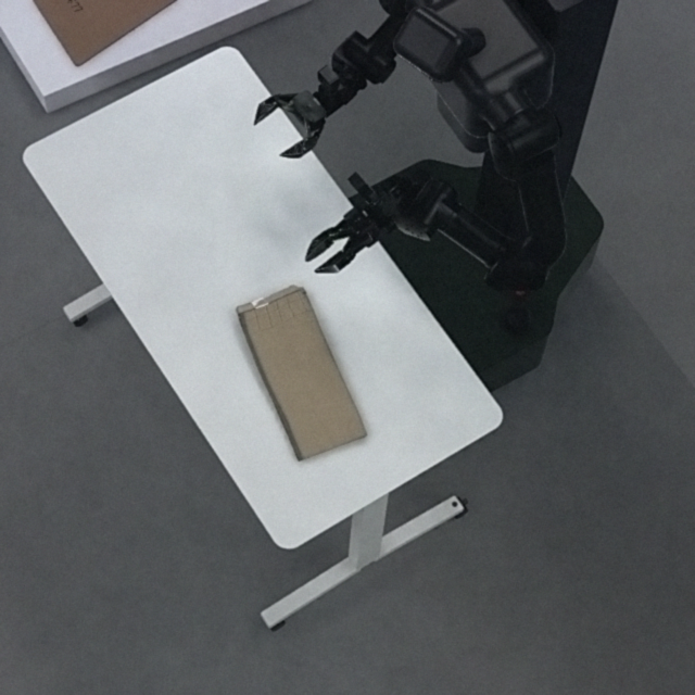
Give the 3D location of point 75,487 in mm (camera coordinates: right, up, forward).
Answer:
(-720, -369, 5070)

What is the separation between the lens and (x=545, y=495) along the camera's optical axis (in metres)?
5.09

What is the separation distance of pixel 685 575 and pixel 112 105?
1.91 meters

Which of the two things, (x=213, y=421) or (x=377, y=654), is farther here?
(x=377, y=654)

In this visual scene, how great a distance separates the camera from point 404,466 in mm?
4265

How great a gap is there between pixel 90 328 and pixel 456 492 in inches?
43.33

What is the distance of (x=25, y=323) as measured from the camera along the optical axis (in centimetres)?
526.4

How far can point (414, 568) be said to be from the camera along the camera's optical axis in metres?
5.00

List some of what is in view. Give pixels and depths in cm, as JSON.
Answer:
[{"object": "long tan slab", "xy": [313, 392], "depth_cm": 431.4}]

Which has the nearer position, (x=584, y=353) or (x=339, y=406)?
(x=339, y=406)

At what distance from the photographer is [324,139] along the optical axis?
5.52 meters

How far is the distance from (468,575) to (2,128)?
1.87 metres

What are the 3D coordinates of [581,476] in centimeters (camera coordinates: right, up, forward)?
(62.4, -34.3, 511.2)

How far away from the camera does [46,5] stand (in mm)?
5569

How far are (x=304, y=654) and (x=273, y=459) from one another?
830 millimetres

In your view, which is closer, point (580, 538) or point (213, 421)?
point (213, 421)

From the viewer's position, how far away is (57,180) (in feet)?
14.92

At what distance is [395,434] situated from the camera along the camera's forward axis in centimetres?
429.7
